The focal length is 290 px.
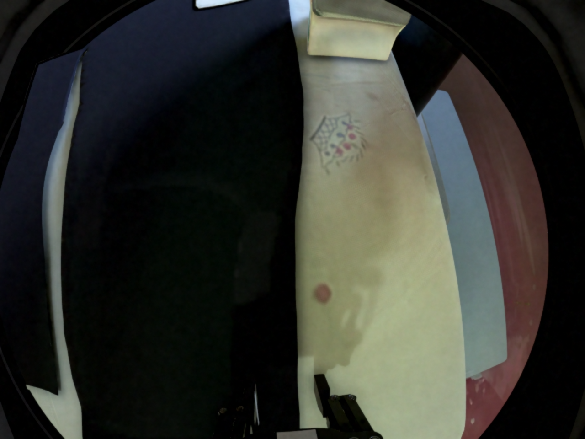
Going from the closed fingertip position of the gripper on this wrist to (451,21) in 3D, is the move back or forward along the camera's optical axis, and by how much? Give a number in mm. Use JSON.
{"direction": "back", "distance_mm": 162}

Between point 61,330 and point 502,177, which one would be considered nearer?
point 61,330

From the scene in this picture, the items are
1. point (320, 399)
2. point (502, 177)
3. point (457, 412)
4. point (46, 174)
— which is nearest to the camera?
point (320, 399)

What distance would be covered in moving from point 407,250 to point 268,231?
4.44 inches

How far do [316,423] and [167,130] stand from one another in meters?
0.271

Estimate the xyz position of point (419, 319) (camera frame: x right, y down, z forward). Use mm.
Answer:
(101, 80, 202)

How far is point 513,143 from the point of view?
3.997 ft

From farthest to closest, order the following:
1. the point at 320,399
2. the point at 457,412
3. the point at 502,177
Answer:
the point at 502,177
the point at 457,412
the point at 320,399

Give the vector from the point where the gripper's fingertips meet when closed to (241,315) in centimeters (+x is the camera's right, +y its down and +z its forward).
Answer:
(-3.1, -4.9, 1.9)

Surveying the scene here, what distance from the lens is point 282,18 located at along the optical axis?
27.7 cm

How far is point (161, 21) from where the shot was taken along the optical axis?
27.0 cm

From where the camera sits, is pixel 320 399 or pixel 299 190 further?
pixel 299 190

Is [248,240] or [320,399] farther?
[248,240]

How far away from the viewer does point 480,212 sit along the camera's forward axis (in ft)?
3.535

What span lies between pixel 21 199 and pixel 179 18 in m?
0.277

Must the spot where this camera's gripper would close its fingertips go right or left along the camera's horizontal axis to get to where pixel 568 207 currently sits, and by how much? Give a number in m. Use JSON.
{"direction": "right", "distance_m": 0.021}

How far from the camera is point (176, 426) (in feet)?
0.541

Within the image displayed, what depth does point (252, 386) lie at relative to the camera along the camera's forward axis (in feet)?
0.556

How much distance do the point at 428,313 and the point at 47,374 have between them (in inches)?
13.37

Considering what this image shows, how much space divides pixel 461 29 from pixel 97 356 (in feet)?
0.859

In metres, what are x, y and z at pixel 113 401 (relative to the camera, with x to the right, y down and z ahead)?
(-0.144, 0.146, 0.164)

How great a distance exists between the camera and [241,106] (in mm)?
238

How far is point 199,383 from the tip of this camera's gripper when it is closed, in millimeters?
63

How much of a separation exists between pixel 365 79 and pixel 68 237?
0.324 metres

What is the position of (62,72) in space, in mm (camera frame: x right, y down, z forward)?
(-294, -189, 246)

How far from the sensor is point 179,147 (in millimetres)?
224

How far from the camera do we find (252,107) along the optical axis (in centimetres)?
23.8
